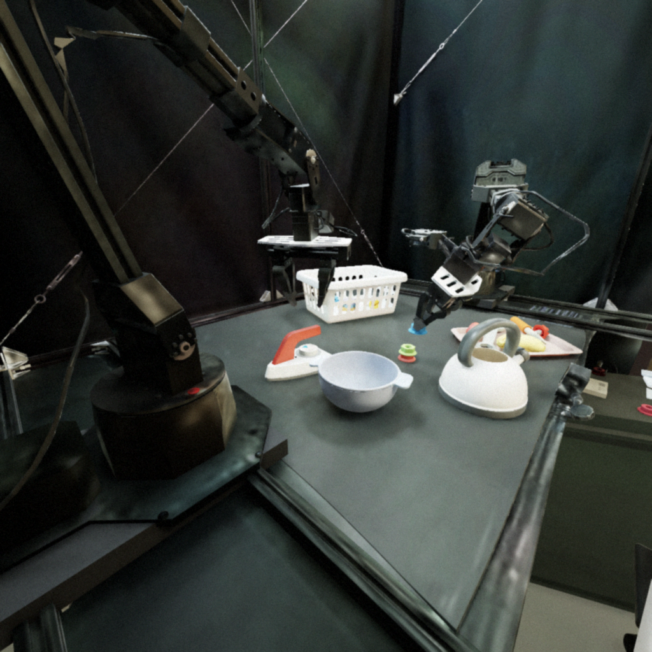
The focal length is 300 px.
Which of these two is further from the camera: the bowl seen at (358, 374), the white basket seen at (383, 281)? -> the white basket
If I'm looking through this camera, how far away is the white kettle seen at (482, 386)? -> around 0.422 m
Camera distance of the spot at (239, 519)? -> around 0.285 m
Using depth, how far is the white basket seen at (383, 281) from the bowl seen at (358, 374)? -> around 0.363 m
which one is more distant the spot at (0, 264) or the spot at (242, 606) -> the spot at (0, 264)
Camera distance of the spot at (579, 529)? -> around 0.785 m
